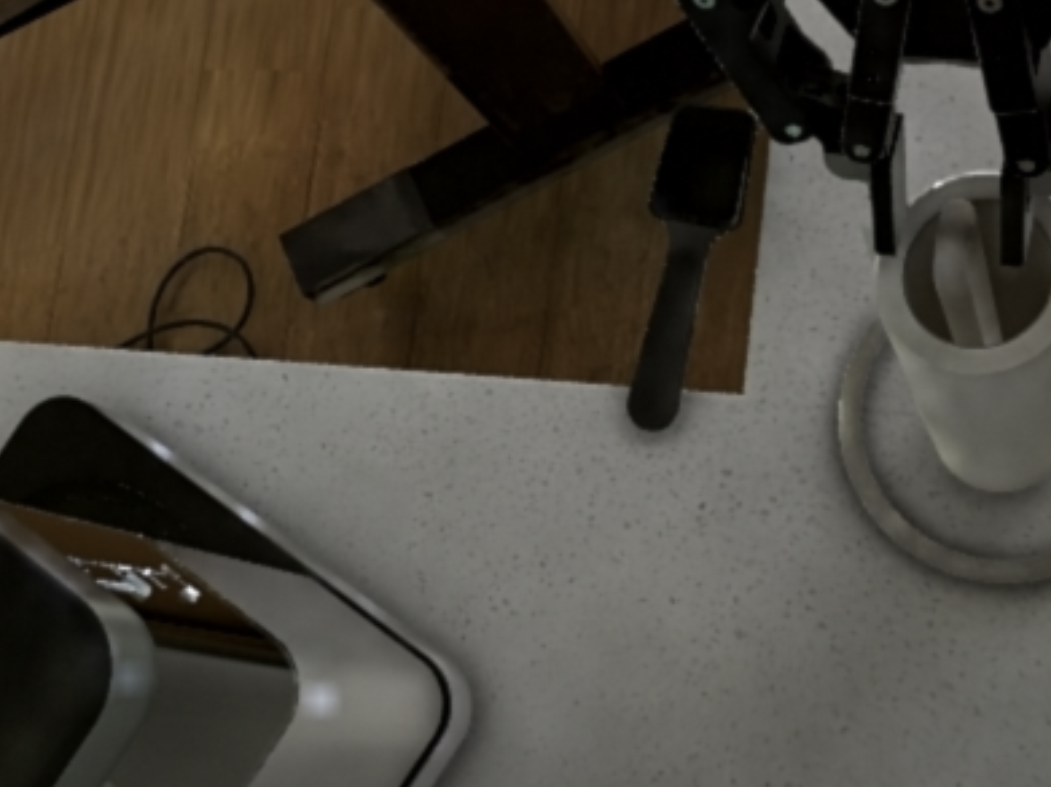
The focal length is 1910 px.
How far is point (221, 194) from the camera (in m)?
2.000
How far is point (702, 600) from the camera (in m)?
0.846
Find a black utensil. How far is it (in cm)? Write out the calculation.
Pixel: (708, 186)
Endpoints: (660, 429), (712, 105)
Size in pixels = √((712 − 660)² + (429 − 105)²) = 328 px
Physical size ≈ 14.9 cm
Depth = focal length × physical size ÷ size in pixels = 1910 × 14.9 ÷ 328 = 86.8 cm
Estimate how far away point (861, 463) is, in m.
0.831
